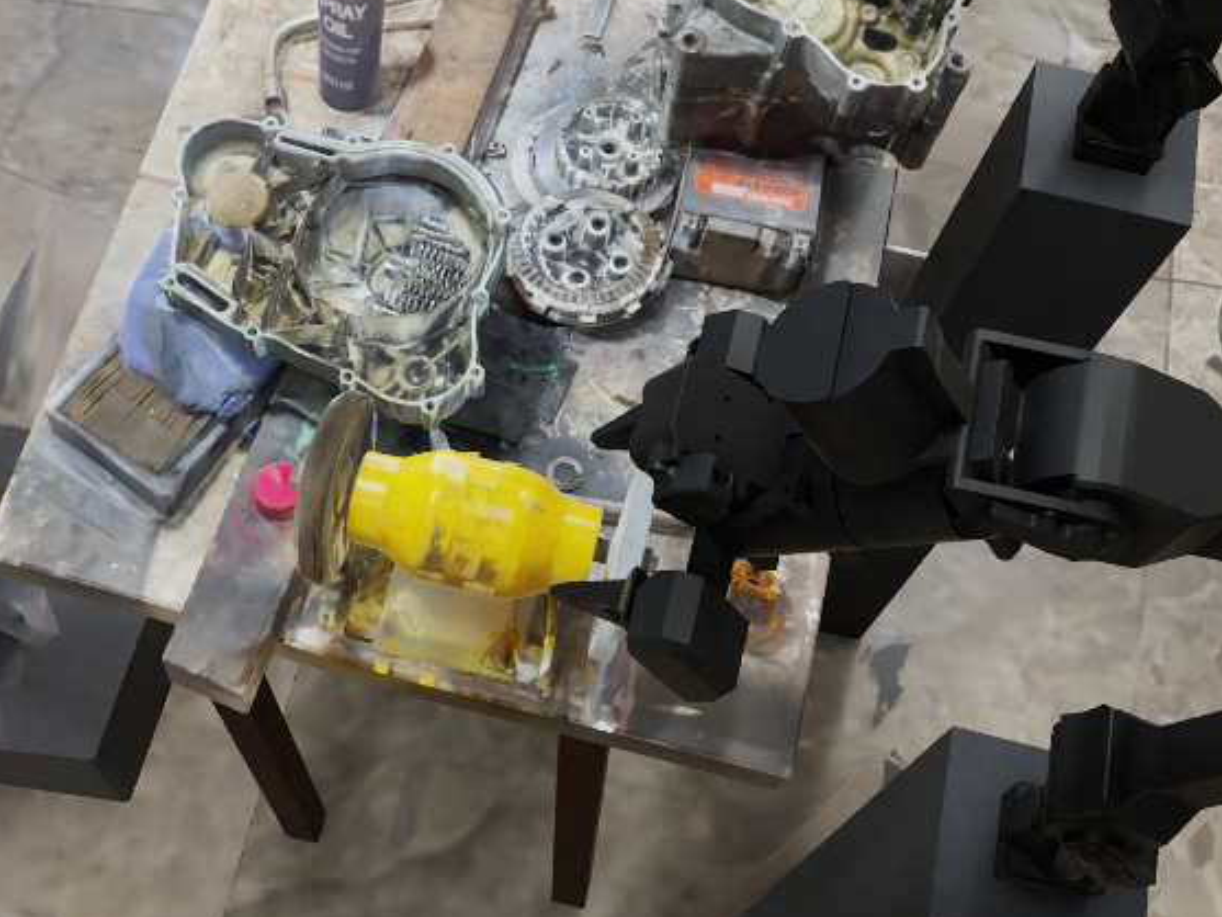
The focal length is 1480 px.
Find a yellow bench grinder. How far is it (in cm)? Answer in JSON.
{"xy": [466, 595], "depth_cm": 97.4}
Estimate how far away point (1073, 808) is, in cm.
84.5
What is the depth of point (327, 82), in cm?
118.9
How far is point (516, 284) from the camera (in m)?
1.127
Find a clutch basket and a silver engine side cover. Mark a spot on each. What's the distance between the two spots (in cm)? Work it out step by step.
Clutch basket: at (586, 277), depth ≈ 111.7 cm
Silver engine side cover: at (303, 233), depth ≈ 107.0 cm
Difference across the image ≈ 21.0 cm
Depth difference = 111.7 − 107.0 = 4.7 cm
Distance = √(difference across the image² + depth difference²) = √(21.0² + 4.7²) = 21.5 cm
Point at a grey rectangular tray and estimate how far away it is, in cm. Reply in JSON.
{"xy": [93, 417], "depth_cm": 105.3}
